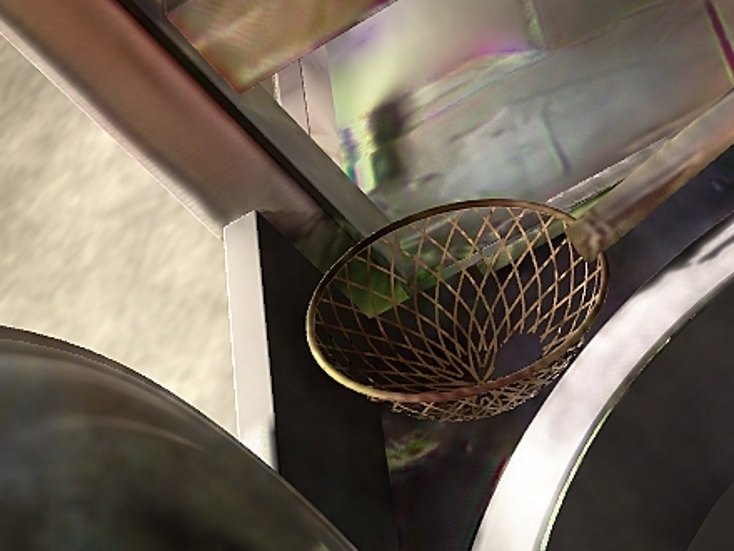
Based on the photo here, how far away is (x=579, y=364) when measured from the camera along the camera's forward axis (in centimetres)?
79.8

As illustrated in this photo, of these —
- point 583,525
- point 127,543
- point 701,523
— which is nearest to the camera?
point 127,543

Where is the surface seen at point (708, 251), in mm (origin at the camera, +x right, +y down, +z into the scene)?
(145, -10, 793)

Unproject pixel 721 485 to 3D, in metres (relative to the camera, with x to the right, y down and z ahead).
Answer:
(0.157, 0.093, 0.824)

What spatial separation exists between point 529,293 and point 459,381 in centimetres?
5.4

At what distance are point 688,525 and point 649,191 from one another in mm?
151

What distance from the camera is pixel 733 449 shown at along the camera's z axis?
0.821m

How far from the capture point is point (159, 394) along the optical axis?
2.114 feet

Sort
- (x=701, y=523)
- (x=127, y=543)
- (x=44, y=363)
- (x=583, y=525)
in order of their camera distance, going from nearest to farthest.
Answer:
(x=127, y=543), (x=44, y=363), (x=583, y=525), (x=701, y=523)

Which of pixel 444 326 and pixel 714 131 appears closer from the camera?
pixel 714 131

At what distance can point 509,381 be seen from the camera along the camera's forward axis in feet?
2.436

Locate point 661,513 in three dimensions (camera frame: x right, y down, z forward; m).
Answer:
(0.127, 0.103, 0.805)

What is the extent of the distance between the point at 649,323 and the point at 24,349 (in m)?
0.297

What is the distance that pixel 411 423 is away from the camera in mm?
840

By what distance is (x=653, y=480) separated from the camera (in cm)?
79.8

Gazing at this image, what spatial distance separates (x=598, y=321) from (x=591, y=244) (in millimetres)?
40

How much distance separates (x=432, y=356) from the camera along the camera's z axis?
839 millimetres

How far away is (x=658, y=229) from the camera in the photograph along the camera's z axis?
82.4cm

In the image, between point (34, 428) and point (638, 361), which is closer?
point (34, 428)

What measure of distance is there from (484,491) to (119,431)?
245mm

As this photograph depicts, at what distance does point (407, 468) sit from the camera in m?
0.825

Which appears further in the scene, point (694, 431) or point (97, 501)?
point (694, 431)

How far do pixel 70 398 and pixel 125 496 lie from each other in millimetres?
44
